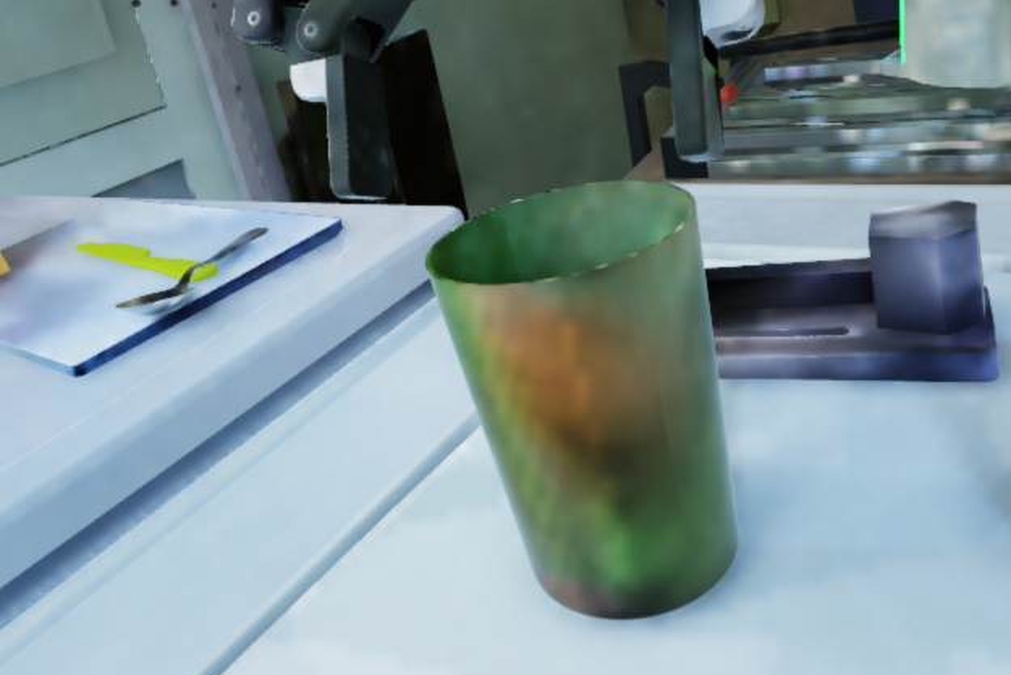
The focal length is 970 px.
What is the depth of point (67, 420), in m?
0.455
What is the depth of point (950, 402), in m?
0.307
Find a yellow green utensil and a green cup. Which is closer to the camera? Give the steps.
Yellow green utensil: pixel (164, 267), depth ≈ 59.5 cm
Green cup: pixel (605, 350), depth ≈ 21.9 cm
Depths: 21.9 < 59.5
Closer: green cup
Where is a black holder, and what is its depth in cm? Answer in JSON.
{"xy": [848, 306], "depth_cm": 36.6}
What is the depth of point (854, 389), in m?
0.326
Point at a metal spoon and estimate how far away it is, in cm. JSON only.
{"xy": [156, 305], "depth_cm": 51.0}
